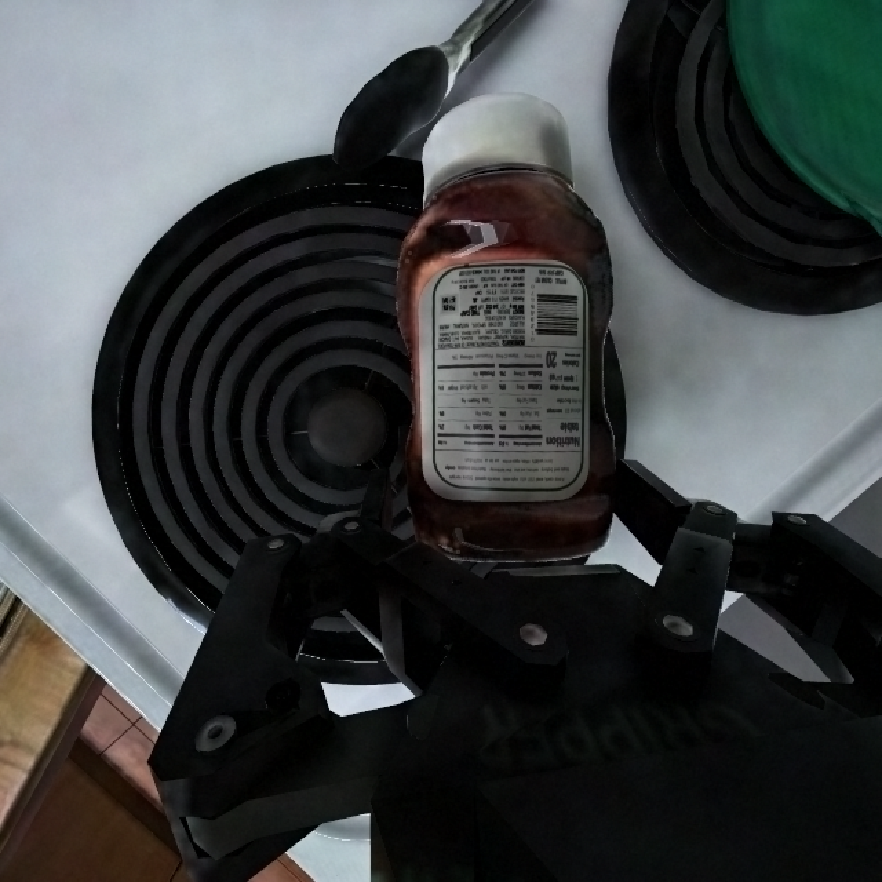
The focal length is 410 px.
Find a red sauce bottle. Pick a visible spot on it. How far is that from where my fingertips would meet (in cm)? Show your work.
Where the fingertips would meet: pixel (497, 471), depth ≈ 17.1 cm
Red sauce bottle: pixel (499, 440), depth ≈ 13.3 cm
Ahead = object depth - fingertip depth = 13.3 - 17.1 = -3.8 cm
Right of the fingertips ≈ -0.4 cm
Down from the fingertips ≈ -1.3 cm
Straight-line distance = √(ahead² + right² + down²) = √((-3.8)² + (-0.4)² + (-1.3)²) = 4.0 cm
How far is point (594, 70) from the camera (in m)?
0.187
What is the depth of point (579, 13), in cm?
18.5
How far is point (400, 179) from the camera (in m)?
0.181
